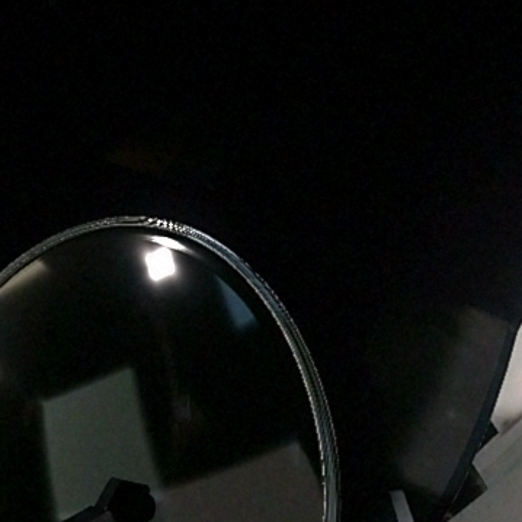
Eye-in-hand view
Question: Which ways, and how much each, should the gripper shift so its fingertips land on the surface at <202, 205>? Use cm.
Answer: Left by 5.1 cm; up by 9.7 cm; forward by 16.1 cm

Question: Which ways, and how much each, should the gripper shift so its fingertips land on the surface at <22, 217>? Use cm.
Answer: Left by 27.8 cm; up by 10.0 cm; forward by 19.9 cm

